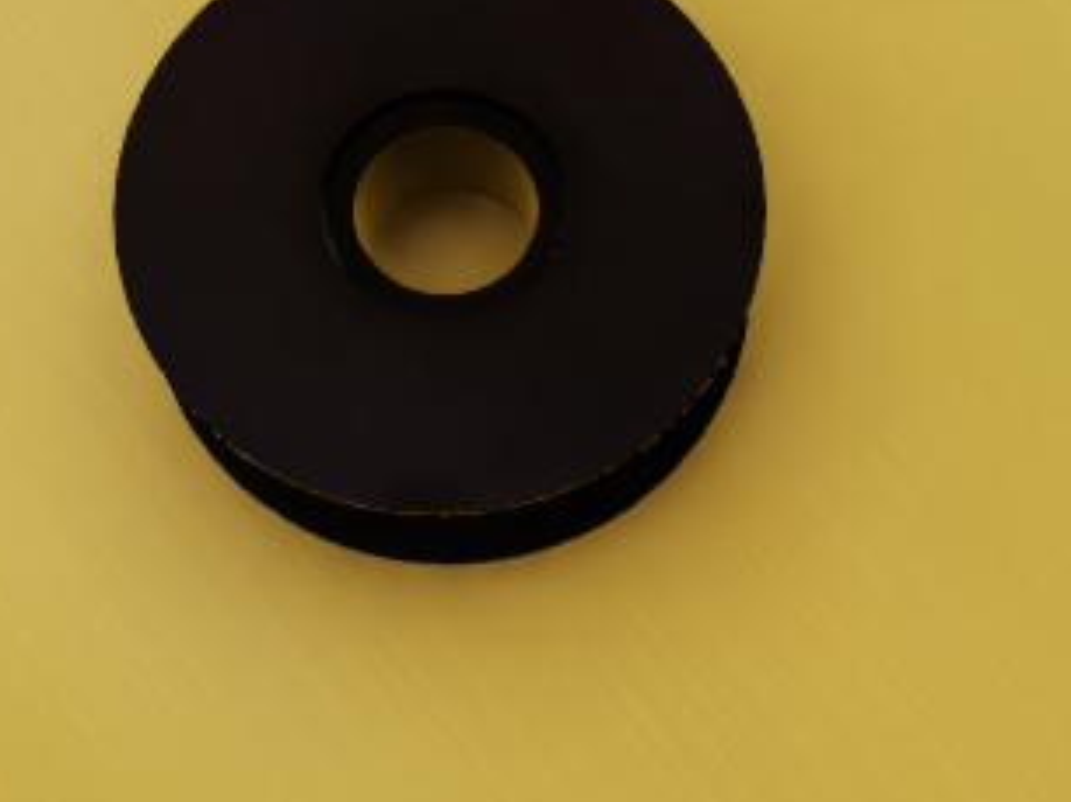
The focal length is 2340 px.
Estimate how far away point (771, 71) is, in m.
0.817
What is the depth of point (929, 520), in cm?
77.9
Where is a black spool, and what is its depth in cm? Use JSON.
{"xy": [358, 397], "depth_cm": 69.7}
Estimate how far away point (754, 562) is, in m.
0.768
